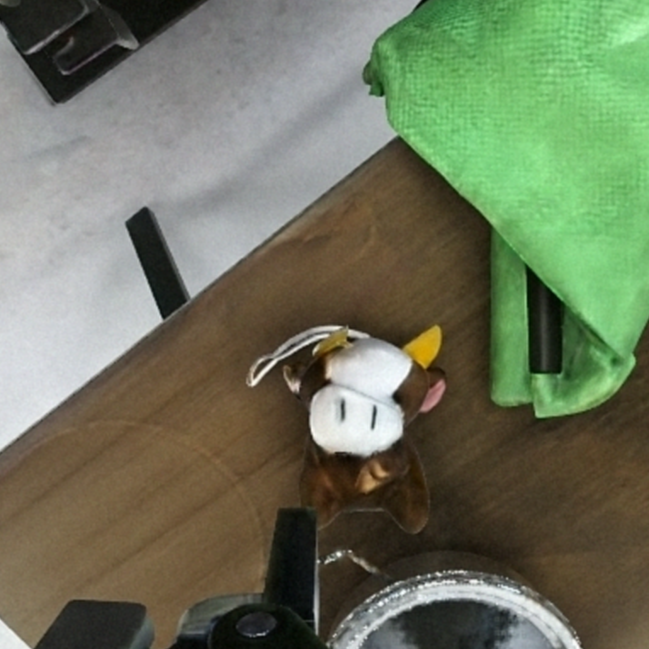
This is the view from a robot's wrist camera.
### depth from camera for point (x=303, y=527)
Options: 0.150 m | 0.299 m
0.150 m

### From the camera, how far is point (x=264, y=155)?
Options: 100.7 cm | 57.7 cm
100.7 cm

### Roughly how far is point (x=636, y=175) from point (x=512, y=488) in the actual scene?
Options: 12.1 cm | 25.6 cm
12.1 cm

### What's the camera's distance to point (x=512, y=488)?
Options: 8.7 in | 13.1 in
13.1 in

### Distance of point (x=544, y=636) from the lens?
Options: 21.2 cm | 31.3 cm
31.3 cm

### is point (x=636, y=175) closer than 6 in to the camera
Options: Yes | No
No

